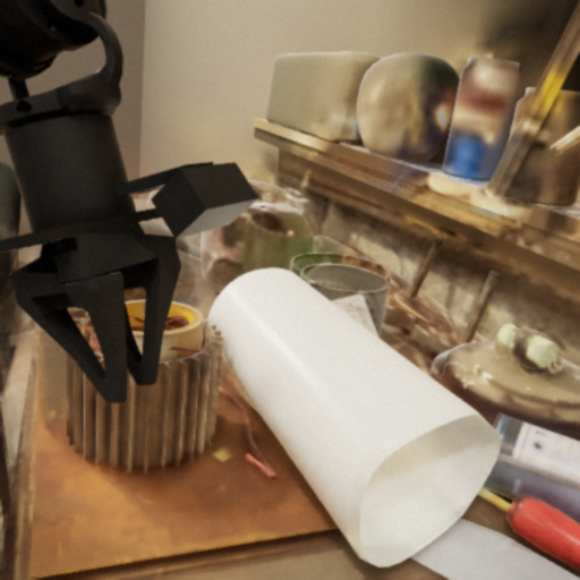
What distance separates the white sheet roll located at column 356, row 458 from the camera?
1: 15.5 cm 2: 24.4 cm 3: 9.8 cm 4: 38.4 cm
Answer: 4
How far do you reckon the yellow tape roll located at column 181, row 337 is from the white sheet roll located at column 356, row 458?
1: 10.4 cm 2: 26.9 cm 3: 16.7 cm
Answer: 3
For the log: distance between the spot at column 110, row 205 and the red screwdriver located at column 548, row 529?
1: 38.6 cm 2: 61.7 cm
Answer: 1
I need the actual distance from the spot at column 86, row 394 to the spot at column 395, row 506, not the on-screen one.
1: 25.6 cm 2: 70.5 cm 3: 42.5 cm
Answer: 1
